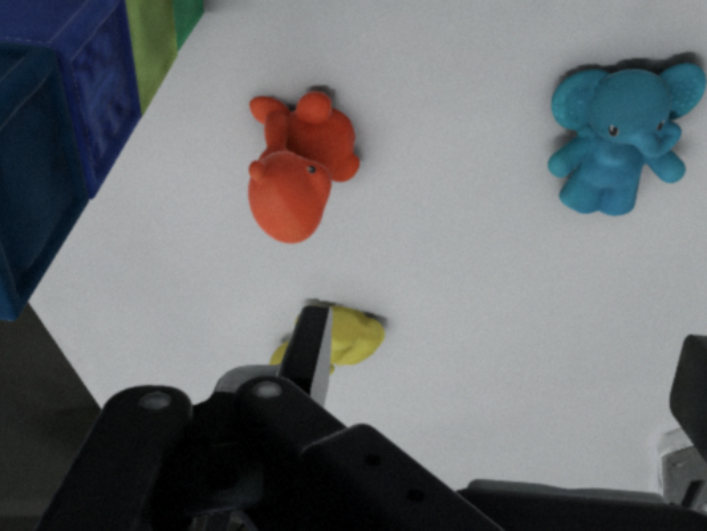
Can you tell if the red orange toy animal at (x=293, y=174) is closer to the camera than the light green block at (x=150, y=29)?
No.
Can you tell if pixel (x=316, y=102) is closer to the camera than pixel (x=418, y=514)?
No.
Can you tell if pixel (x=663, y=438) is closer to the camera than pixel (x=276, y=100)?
No.
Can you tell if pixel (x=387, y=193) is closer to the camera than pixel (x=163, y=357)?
Yes.
